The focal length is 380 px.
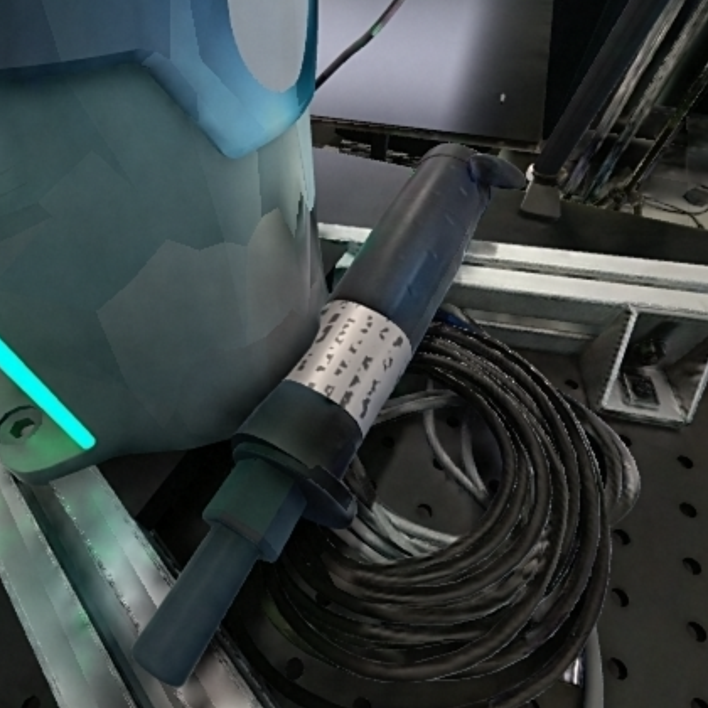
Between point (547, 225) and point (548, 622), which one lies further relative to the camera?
point (547, 225)

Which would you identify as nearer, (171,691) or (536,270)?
(171,691)

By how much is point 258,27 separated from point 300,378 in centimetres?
8.0

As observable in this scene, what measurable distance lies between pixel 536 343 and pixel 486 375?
0.250 feet

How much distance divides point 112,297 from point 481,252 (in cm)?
19.2

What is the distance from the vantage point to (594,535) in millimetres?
145

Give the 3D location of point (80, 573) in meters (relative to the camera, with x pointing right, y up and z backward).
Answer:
(-0.093, -0.075, -0.103)

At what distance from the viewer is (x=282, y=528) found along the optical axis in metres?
0.103

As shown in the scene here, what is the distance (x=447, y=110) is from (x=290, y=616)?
56.8cm

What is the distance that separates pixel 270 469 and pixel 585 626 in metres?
0.123

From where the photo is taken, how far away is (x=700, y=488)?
194 mm

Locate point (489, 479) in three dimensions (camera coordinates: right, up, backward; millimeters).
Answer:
(57, -62, -181)

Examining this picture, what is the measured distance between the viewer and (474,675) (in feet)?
0.386

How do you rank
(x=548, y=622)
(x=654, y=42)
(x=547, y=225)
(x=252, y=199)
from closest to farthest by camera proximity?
(x=252, y=199) < (x=548, y=622) < (x=547, y=225) < (x=654, y=42)

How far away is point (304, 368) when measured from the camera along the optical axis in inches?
4.83

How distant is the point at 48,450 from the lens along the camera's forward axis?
0.110 m

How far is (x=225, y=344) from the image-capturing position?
4.45 inches

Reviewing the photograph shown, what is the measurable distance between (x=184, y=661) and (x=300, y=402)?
7.4 cm

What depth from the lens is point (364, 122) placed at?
19.56 inches

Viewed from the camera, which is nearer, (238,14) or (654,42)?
(238,14)

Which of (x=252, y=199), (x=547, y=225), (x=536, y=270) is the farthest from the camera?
(x=547, y=225)

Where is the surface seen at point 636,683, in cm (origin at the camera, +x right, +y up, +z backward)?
(9.4, -11.7, -13.6)

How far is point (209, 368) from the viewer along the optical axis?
0.114 m
